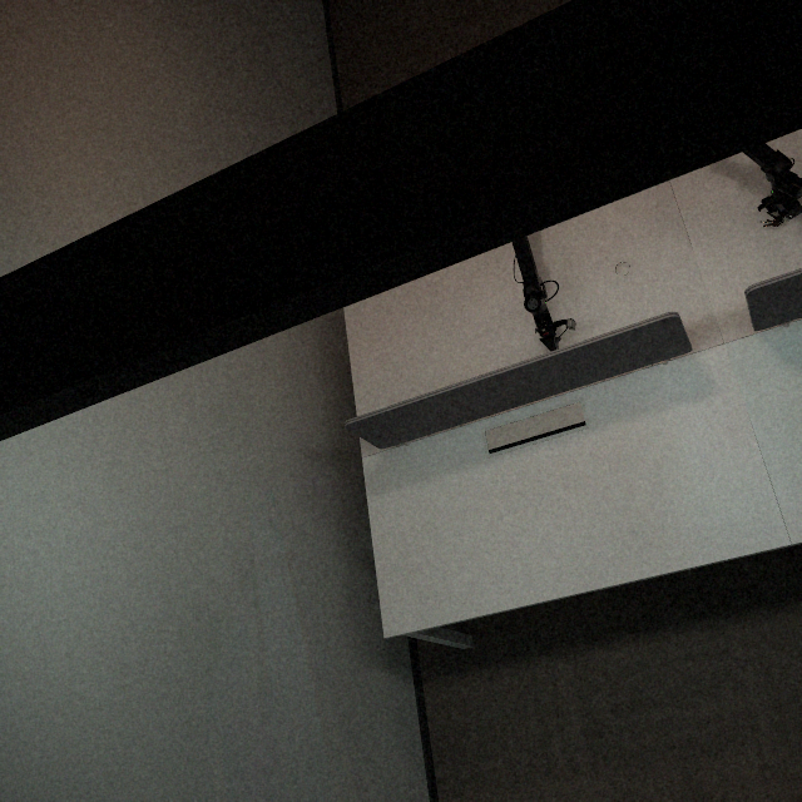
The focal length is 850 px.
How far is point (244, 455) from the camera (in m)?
3.014
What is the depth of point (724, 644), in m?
3.247
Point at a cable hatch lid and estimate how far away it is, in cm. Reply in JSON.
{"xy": [544, 424], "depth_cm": 306.5}
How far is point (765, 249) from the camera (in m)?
2.915
